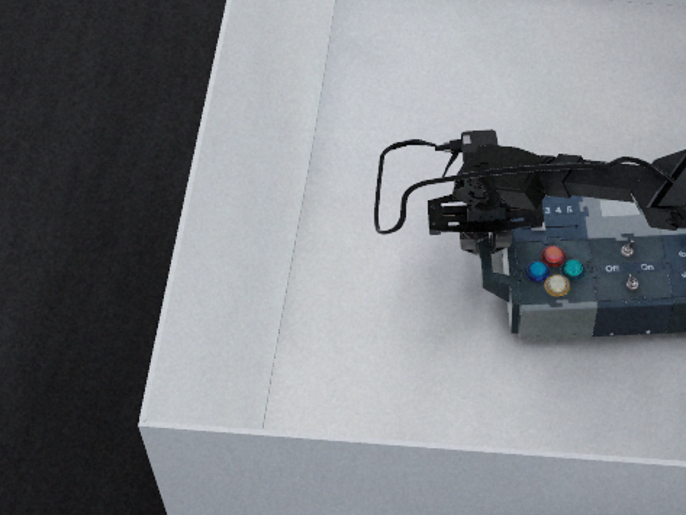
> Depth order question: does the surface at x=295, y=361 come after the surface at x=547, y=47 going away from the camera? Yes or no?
no
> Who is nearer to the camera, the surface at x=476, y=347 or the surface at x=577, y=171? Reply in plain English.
Of the two, the surface at x=476, y=347 and the surface at x=577, y=171, the one nearest the camera is the surface at x=577, y=171.
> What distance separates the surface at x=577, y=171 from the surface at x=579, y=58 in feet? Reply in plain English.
The vector from the surface at x=577, y=171 to the surface at x=579, y=58 has a length of 2.1 ft.
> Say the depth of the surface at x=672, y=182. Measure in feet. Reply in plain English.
Relative to the camera, the surface at x=672, y=182 sits at a depth of 5.1 ft.
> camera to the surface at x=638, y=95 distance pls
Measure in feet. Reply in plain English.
The estimated depth of the surface at x=638, y=95 from the camera is 7.2 ft.
